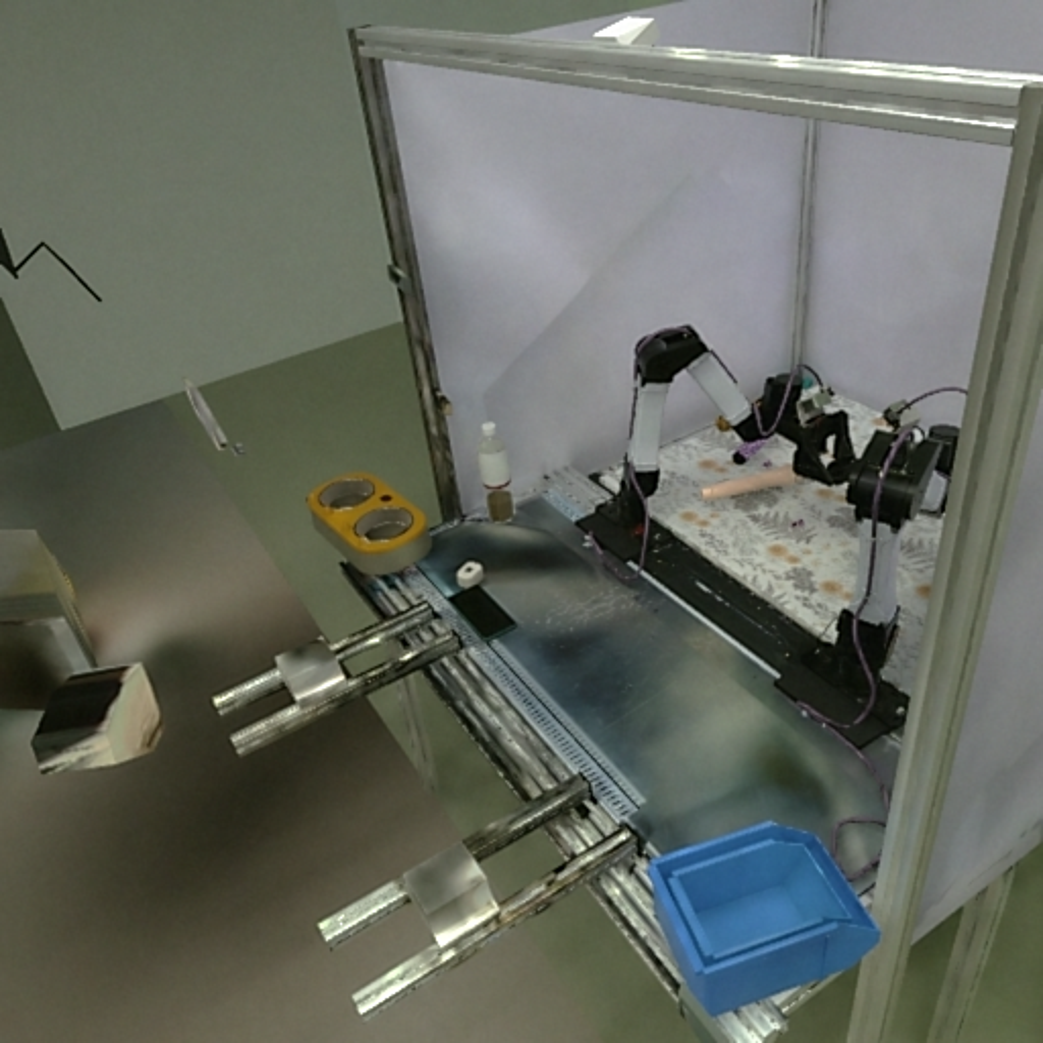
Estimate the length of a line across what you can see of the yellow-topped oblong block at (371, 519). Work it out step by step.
Real size ≈ 18.8 cm
Edges: (340, 553), (396, 493)
Size in pixels = √((396 − 340)² + (553 − 493)²) = 82 px
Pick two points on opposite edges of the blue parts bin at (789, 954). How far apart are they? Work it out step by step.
Real size ≈ 24.5 cm
Edges: (668, 943), (847, 883)
Size in pixels = √((847 − 668)² + (943 − 883)²) = 189 px
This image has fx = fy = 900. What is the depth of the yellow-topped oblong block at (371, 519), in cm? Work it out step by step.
Depth = focal length × real size / size in pixels = 900 × 18.8 / 82 = 206.3 cm
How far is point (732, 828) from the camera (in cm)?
130.4
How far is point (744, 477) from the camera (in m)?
1.998
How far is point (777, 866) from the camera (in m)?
1.189
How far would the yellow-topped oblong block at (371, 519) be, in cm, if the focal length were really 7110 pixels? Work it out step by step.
Depth = focal length × real size / size in pixels = 7110 × 18.8 / 82 = 1630.1 cm
